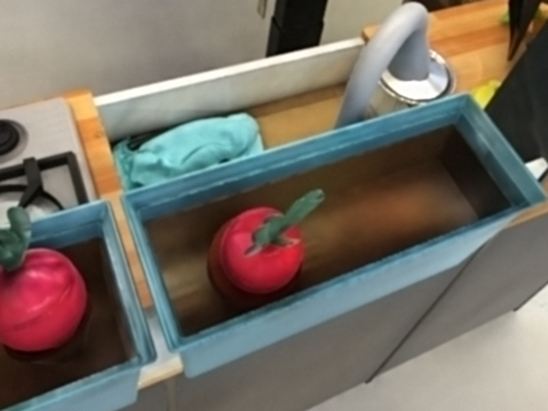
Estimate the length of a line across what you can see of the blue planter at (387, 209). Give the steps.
True span ≈ 26.4 cm
Edge pixels: (147, 288), (526, 165)
Apparent span = sqrt((526 - 147)^2 + (288 - 165)^2) = 398 px
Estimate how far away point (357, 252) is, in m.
0.42
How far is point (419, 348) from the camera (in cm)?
97.7
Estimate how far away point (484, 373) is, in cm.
106.2
